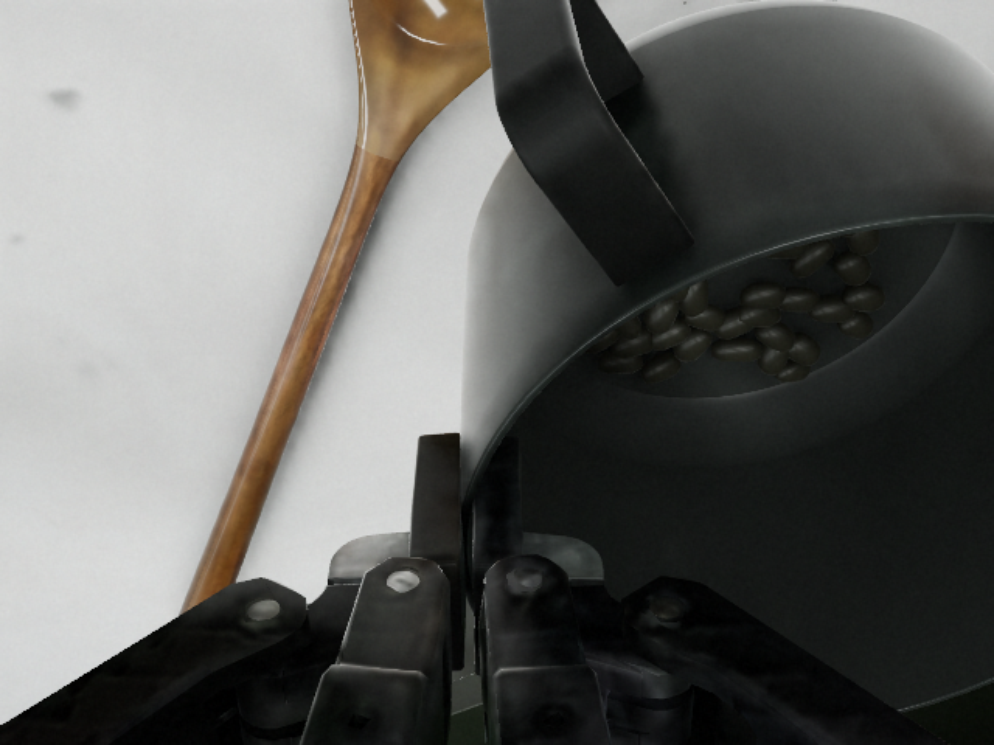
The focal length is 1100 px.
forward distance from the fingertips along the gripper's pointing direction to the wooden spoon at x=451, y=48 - 11.3 centimeters.
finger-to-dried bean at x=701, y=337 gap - 8.5 centimeters.
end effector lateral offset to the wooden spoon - 0.6 centimeters left.
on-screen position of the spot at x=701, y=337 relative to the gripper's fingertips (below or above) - Above.
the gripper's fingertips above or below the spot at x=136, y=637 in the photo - Above.
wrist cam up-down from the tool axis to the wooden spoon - 5.2 centimeters up.
